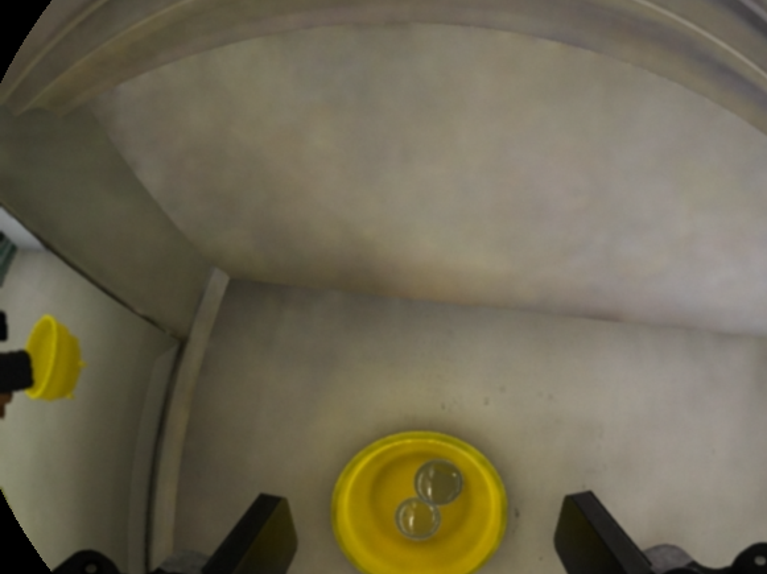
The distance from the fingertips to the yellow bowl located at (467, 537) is four centimetres.
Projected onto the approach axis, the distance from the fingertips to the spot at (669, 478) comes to three centimetres.
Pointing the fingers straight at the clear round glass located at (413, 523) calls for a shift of zero centimetres to the left and three centimetres down.
